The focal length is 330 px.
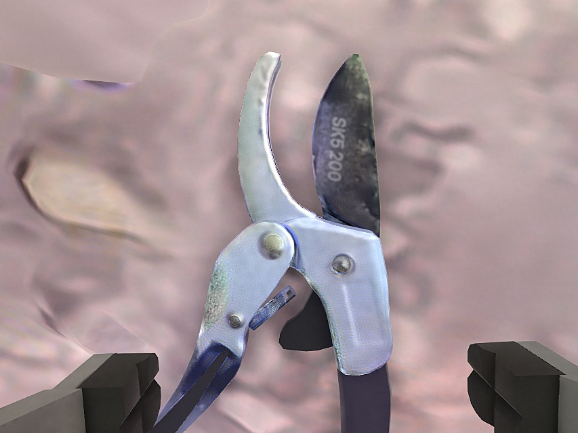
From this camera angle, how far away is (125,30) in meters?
0.12

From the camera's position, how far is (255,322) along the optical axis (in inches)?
4.68

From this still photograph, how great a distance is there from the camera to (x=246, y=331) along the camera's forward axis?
11.6 centimetres

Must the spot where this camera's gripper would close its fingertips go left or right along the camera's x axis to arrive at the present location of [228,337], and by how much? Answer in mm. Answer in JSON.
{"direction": "left", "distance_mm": 28}

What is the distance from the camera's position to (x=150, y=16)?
125 millimetres

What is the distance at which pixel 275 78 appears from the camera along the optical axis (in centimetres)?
11.7

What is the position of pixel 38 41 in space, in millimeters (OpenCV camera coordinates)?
(-88, -62, 114)

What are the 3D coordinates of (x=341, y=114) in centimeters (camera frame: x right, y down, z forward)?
(1.8, -3.6, 11.3)

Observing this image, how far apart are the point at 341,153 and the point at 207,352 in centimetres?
8.5

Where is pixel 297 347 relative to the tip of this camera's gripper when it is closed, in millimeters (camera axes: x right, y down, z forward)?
(-3, 7, 34)

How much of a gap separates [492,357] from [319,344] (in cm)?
5.7

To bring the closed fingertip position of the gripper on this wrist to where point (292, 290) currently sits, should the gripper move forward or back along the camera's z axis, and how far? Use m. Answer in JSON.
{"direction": "forward", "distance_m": 0.035}

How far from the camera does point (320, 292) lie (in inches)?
4.37

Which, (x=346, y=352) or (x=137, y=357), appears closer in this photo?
(x=137, y=357)

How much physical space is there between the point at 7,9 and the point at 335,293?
14.7 cm

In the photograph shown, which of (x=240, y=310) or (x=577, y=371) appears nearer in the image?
(x=577, y=371)

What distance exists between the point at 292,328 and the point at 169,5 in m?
0.13

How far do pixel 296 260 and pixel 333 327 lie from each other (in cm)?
2.6

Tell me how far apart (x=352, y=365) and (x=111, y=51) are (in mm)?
145

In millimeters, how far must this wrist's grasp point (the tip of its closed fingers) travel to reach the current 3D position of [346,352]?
31

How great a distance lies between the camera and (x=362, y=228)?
115 millimetres

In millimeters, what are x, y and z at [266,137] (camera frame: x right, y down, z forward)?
(-8, -27, 111)

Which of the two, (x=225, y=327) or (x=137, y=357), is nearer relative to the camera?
(x=137, y=357)

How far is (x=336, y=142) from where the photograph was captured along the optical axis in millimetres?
114

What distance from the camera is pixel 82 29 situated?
118 mm
